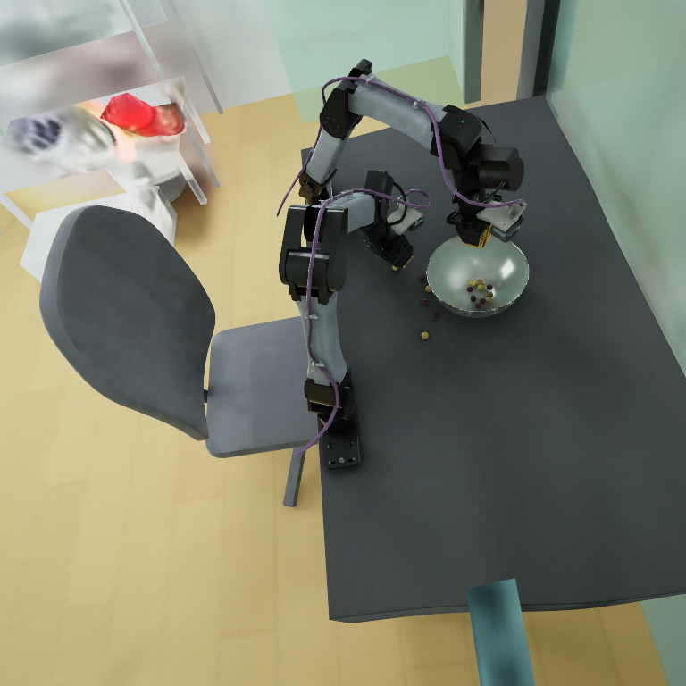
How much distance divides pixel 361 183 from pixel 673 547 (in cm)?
108.3

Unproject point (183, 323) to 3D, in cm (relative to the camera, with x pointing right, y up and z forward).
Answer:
(-42.3, 5.1, 134.1)

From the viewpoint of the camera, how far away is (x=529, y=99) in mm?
1440

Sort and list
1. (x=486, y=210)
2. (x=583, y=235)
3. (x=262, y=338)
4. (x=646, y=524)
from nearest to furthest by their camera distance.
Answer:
(x=646, y=524) < (x=486, y=210) < (x=583, y=235) < (x=262, y=338)

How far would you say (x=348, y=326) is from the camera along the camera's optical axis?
3.842ft

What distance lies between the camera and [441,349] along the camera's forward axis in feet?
3.589

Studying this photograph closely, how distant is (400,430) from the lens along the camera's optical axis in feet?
3.349

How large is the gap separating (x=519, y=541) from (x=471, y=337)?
1.377 feet

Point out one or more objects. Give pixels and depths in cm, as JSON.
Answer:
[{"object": "office chair", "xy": [107, 273], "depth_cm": 110.8}, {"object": "mixing bowl", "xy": [446, 279], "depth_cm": 115.4}]

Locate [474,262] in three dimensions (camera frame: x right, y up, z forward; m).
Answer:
(0.302, 0.185, 1.159)

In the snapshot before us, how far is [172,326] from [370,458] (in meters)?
0.630

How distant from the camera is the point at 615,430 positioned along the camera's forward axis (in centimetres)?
93.8

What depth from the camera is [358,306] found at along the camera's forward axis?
119.4 cm

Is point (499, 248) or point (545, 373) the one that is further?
point (499, 248)

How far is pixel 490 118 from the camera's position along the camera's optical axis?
1.432 meters

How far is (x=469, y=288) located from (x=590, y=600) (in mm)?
641

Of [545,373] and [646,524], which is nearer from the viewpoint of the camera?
[646,524]

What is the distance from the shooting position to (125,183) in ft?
8.365
